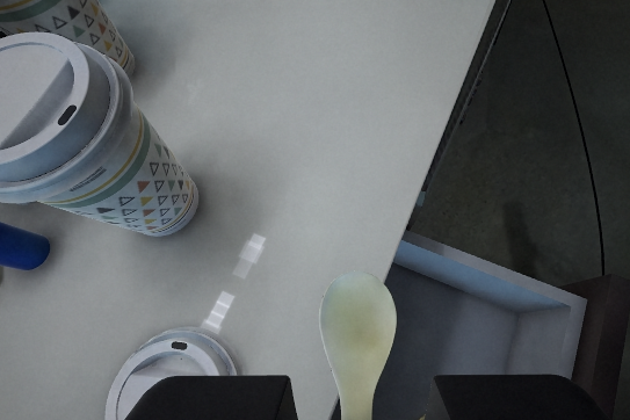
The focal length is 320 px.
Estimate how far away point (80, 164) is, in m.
0.150
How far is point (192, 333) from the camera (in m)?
0.227
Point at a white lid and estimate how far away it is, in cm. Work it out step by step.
Position in the image: (62, 89)
Edges: (52, 33), (52, 195)
Span in the image = 195 - 33 = 162 px
Physical span ~ 8.1 cm
Distance = focal length * physical span / span in the image = 320 * 8.1 / 162 = 16.0 cm
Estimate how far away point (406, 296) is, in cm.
40.4
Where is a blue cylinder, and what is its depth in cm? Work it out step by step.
Position in the image: (24, 252)
Edges: (0, 265), (12, 225)
Span in the image = sqrt((12 - 0)**2 + (265 - 225)**2) = 42 px
Physical span ~ 3.0 cm
Distance = focal length * physical span / span in the image = 320 * 3.0 / 42 = 22.9 cm
